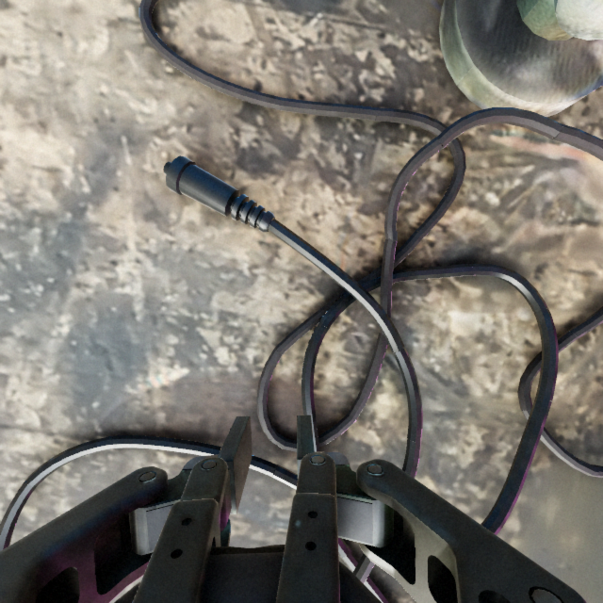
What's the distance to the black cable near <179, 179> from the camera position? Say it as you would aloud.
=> Nineteen centimetres
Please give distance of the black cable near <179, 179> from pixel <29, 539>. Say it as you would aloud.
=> Seventeen centimetres
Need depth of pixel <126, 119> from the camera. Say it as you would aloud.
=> Twenty centimetres
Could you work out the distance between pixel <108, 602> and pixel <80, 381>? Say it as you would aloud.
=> Sixteen centimetres
